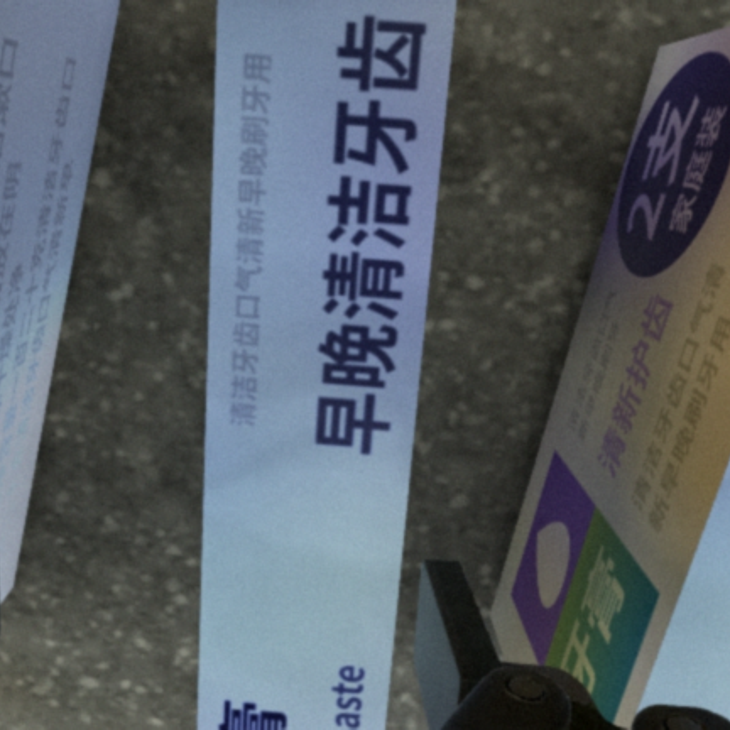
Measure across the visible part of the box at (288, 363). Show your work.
True size ≈ 4.9 cm
Edges: (208, 361), (420, 367)
Size in the image = √((420 − 208)² + (367 − 361)²) = 212 px
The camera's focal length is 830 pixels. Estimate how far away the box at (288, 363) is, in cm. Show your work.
Distance = focal length × true size / size in the image = 830 × 4.9 / 212 = 19.2 cm
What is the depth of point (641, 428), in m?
0.24
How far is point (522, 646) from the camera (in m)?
0.30
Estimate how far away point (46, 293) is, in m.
0.30
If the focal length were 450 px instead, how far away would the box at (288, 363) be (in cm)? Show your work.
Distance = focal length × true size / size in the image = 450 × 4.9 / 212 = 10.4 cm
